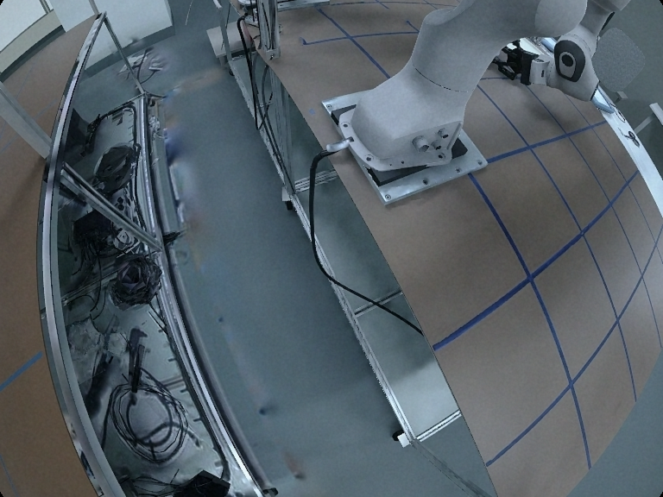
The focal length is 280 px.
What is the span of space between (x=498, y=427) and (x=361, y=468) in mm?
940

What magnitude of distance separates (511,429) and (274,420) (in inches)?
38.61

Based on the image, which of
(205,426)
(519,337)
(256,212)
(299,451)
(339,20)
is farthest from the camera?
(256,212)

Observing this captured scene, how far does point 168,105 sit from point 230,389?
179.2cm

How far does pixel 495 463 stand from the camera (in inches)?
12.55

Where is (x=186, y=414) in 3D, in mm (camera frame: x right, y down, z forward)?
(-584, 671, 905)

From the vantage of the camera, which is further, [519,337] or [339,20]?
[339,20]

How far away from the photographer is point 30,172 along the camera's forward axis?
0.43m

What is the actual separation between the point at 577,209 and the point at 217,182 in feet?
4.91

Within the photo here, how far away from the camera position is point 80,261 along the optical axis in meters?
1.06

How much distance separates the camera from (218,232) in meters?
1.28

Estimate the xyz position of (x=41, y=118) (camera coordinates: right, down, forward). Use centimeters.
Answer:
(-93.0, -41.7, 49.4)

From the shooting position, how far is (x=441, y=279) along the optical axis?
416 mm

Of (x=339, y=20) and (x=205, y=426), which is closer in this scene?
(x=339, y=20)

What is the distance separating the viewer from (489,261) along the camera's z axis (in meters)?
0.43

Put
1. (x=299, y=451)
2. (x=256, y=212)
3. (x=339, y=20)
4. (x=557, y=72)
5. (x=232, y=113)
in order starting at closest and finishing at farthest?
(x=557, y=72)
(x=339, y=20)
(x=299, y=451)
(x=256, y=212)
(x=232, y=113)

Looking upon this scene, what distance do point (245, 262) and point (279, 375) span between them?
0.52 meters

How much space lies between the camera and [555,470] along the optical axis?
305 mm

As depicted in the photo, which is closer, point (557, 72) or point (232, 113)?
point (557, 72)

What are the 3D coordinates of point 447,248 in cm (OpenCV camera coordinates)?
(18.8, 0.1, 43.4)

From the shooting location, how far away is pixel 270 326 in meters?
1.17

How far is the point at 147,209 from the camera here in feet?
3.85

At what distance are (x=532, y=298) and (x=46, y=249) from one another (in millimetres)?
977
